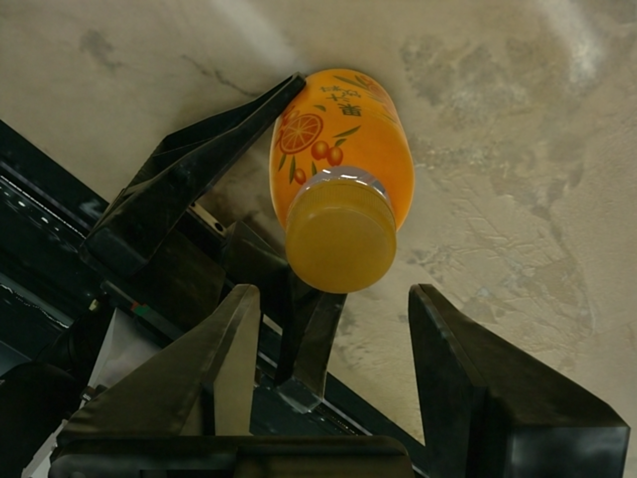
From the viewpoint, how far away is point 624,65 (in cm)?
27.7

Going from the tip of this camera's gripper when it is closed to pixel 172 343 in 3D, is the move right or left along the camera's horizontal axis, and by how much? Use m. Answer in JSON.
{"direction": "left", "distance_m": 0.040}

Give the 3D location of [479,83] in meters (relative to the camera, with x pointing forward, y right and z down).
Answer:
(0.284, 0.081, -0.078)

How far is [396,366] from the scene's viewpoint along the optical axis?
39.8 centimetres

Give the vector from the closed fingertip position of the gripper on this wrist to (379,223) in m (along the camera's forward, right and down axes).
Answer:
(0.016, 0.015, -0.032)

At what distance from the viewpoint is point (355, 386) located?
41.1cm

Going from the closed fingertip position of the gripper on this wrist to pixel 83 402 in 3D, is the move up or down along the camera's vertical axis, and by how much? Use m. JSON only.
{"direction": "down", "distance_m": 0.032}

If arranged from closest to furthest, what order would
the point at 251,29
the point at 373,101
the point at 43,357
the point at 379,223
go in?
1. the point at 379,223
2. the point at 373,101
3. the point at 251,29
4. the point at 43,357

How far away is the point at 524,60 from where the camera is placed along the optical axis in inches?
10.91

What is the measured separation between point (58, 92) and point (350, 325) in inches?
8.75

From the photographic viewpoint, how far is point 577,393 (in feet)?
0.365

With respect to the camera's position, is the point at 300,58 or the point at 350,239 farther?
the point at 300,58

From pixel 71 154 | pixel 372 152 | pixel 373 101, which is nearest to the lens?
pixel 372 152

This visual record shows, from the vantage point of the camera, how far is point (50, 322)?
0.379 m

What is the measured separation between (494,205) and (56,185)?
25.9 cm

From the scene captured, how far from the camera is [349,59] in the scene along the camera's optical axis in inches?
11.01

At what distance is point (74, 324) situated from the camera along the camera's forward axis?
28.9 centimetres

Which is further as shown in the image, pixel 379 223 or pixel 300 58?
pixel 300 58

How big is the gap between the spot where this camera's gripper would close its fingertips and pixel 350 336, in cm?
21.0

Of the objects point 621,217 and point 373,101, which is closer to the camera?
point 373,101

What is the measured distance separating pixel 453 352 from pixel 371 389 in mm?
296

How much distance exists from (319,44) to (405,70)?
0.045m

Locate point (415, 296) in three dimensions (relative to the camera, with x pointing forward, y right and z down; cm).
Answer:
(16.7, 2.9, 1.7)

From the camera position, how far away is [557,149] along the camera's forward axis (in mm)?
302

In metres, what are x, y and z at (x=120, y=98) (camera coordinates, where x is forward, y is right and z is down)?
(0.295, -0.103, -0.073)

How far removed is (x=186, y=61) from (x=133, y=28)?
29mm

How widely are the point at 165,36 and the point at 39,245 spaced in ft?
0.513
